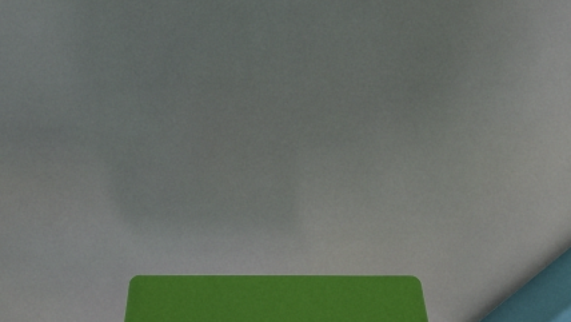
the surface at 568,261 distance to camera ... 17 centimeters
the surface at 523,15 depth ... 14 centimeters
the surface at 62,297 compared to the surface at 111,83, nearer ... The surface at 111,83
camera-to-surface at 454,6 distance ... 14 centimeters
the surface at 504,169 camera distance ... 16 centimeters
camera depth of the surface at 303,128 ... 16 centimeters
